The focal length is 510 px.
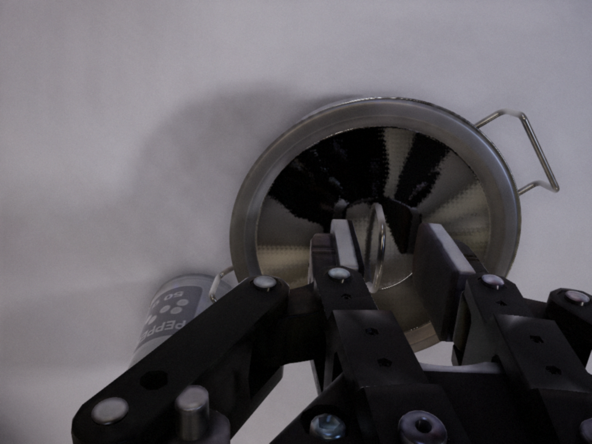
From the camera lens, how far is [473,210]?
7.00 inches

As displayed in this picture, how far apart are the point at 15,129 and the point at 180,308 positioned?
0.096 metres

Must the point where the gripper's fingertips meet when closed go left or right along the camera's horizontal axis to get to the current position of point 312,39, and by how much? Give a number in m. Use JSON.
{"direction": "left", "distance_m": 0.022}

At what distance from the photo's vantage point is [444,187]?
17.4 cm

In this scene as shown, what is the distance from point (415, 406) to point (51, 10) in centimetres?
18.5

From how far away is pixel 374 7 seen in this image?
186mm

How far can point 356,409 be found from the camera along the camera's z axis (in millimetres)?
83

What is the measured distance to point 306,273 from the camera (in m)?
0.186

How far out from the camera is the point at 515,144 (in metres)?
0.206

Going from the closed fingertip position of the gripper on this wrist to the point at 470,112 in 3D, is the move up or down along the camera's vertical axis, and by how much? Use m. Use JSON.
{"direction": "up", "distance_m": 0.052}

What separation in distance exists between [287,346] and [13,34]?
0.515 feet

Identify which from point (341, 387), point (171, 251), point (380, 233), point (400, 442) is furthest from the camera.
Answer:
point (171, 251)

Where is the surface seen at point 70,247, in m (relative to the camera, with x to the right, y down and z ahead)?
(-0.098, 0.011, 0.223)

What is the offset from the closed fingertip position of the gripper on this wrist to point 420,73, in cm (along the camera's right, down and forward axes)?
(1.9, -6.5, 2.3)

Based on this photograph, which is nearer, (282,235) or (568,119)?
(282,235)

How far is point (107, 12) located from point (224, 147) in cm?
6.4

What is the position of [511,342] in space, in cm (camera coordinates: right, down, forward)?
(4.0, 2.3, 9.6)

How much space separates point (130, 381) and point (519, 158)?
177 millimetres

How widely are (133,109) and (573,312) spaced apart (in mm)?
164

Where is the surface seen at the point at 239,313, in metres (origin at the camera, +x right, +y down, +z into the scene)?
(-0.012, 0.019, 0.109)

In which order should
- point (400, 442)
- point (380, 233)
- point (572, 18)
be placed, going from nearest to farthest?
point (400, 442)
point (380, 233)
point (572, 18)

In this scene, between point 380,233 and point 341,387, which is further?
point 380,233

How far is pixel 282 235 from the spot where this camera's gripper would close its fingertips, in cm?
3.4

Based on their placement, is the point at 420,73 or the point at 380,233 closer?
the point at 380,233

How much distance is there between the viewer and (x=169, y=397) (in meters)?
0.085

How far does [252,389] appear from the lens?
0.383 ft

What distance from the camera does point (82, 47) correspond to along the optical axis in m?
0.191
